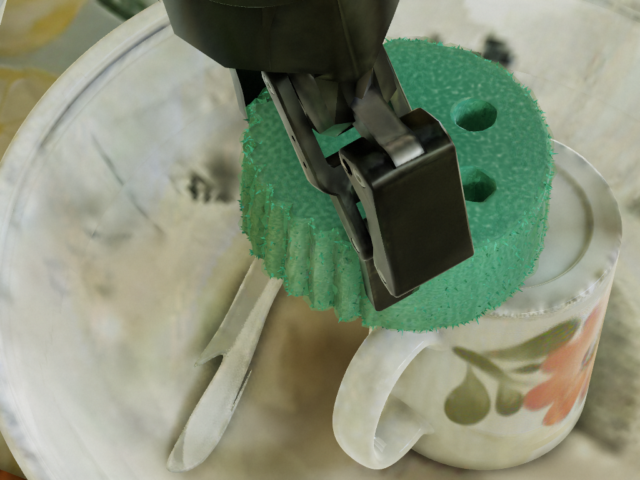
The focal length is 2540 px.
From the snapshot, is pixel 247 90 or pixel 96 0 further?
pixel 96 0

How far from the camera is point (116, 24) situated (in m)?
1.067

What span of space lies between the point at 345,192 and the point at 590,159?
27.4 centimetres

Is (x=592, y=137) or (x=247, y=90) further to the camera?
(x=592, y=137)

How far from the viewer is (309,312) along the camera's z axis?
0.965 meters

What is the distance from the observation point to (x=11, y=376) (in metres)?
0.875

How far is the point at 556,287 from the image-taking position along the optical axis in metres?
0.857

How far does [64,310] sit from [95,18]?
0.608 feet

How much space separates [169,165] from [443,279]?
8.29 inches

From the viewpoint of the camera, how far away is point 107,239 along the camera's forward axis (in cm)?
95.5

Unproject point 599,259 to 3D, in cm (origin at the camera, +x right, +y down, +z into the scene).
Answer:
(9.5, 0.7, 86.5)

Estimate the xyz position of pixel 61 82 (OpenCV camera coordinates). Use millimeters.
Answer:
(-96, -59, 948)

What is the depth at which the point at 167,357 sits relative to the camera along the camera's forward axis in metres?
0.945

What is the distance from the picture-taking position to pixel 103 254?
952mm

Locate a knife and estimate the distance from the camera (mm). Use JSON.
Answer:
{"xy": [259, 298], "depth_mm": 959}

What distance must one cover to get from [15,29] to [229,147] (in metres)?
0.126

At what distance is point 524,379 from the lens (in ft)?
2.892
